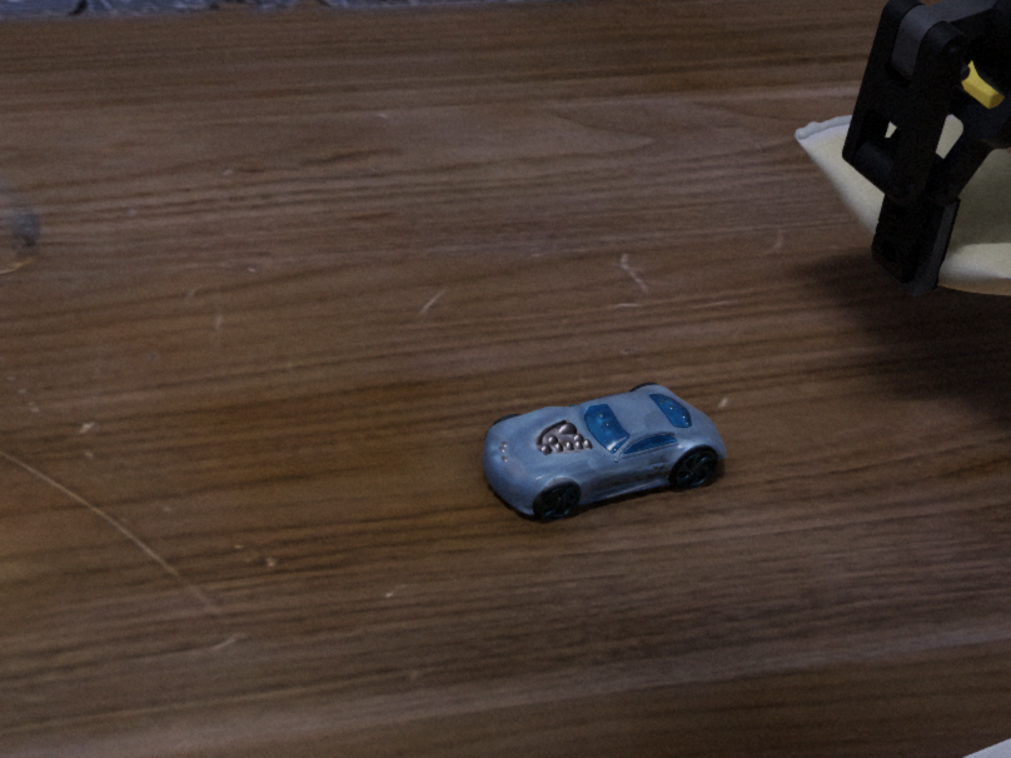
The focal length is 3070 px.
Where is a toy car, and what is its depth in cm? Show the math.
Location: (566, 477)
Edge pixels: (590, 400), (613, 497)
Span in the image = √((613 − 590)² + (497 − 400)²) = 100 px
True span ≈ 3.0 cm
Depth = focal length × true span / span in the image = 3070 × 3.0 / 100 = 92.1 cm
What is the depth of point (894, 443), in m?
0.958
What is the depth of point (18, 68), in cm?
101.7
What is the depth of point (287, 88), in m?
1.043
